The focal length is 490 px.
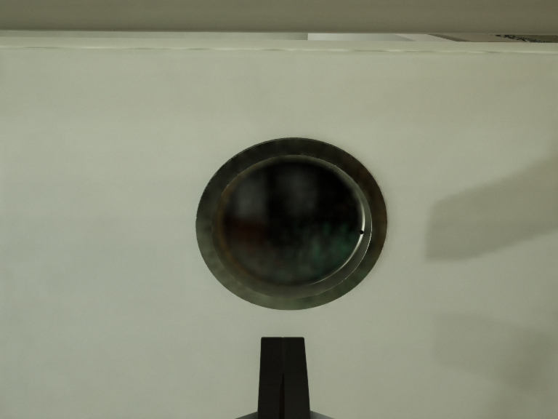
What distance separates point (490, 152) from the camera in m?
0.152

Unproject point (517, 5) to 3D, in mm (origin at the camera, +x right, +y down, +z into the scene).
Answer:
(90, -77, 186)

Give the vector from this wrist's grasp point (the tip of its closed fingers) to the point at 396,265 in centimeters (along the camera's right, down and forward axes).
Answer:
(3.9, -2.3, 3.5)

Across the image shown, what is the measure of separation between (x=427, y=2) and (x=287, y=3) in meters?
0.052

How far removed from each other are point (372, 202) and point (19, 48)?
11.2 centimetres

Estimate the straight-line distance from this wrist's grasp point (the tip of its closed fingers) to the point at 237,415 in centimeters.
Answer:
7.4

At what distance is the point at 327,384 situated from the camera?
0.188 metres

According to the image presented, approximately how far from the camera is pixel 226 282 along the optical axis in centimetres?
16.8

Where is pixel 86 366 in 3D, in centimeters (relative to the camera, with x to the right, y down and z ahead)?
(-7.1, 5.8, 18.2)

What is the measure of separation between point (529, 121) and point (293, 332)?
0.104m

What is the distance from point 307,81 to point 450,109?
0.043 metres

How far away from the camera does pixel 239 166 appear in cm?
15.1

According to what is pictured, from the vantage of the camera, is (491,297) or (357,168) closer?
(357,168)

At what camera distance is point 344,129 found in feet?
0.487

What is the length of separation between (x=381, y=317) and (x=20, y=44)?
14.5 cm

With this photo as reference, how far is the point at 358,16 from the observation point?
0.611 feet

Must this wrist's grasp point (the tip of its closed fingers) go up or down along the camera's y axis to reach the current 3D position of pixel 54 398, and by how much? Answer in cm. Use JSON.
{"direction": "down", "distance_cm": 3.0}

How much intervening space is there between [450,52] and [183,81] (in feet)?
0.252

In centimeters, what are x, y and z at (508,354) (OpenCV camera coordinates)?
(8.6, 5.4, 18.4)

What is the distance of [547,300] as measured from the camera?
0.574ft

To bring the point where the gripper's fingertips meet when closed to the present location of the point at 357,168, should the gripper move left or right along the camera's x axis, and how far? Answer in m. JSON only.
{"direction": "right", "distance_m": 0.023}

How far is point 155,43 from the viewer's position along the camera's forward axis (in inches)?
6.02

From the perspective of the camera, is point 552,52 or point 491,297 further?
point 491,297

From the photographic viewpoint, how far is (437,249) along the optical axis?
0.165 metres
